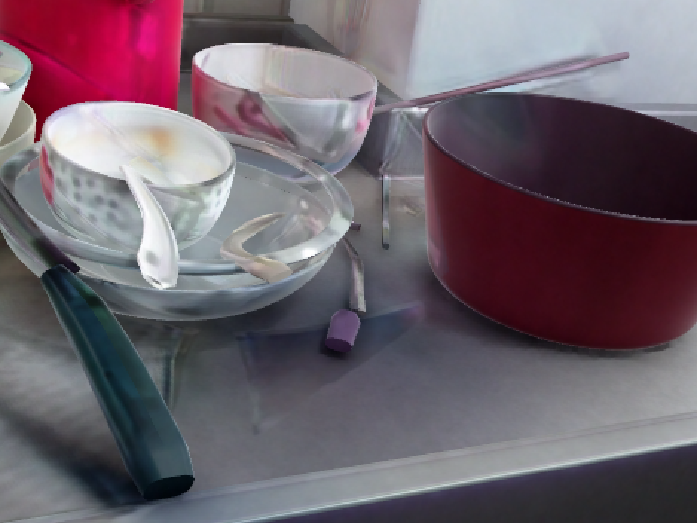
* **lens-to-white utensil @ <159, 248> distance:** 46.1 cm
* **camera depth of the long dark-handled utensil @ <128, 404>:** 40.5 cm
* **depth of the small knife @ <344, 338>:** 51.8 cm
* **point <149, 80> depth estimate:** 64.6 cm
